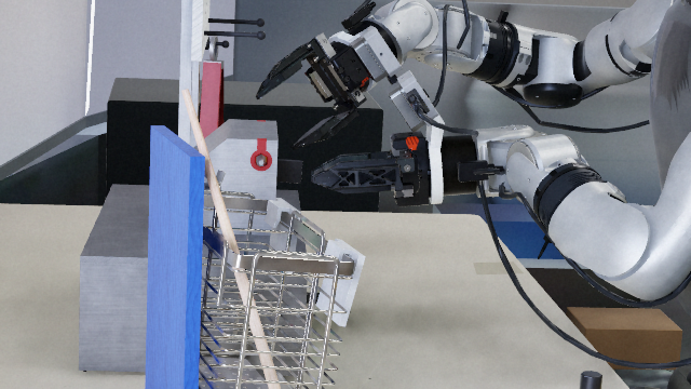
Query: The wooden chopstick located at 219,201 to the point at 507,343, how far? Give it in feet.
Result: 1.6 feet
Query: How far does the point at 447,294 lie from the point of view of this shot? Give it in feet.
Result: 5.2 feet
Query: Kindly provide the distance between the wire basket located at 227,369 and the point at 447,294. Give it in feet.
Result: 1.5 feet
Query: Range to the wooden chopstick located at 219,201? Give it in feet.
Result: 3.4 feet
